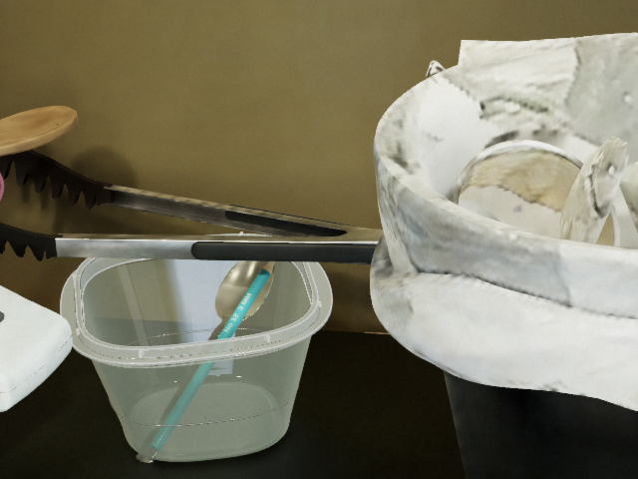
Distance of the teal rod at (235,319) relative to the wooden spoon at (43,128)? Roughly is fine. Don't use digits.
Eighteen centimetres
How far away does the teal rod at (235,319) sit from the point where this was shot? Roughly is fine. Don't use digits.
One hundred thirty-nine centimetres
Estimate how far pixel (43,6) lies from pixel (104,256) in the physical scene. Roughly is fine. Don't use digits.
Eighteen centimetres
Please report the distance between the lens and the wooden spoon at (43,128). Roughly is fine. Don't use digits.
One hundred forty-three centimetres
i need the depth for pixel (297,82)
Roughly is fine. Don't use digits.
One hundred forty-five centimetres
Can you measure pixel (267,256) to pixel (633,43)? Roughly is fine. Don't use digits.
Thirty centimetres
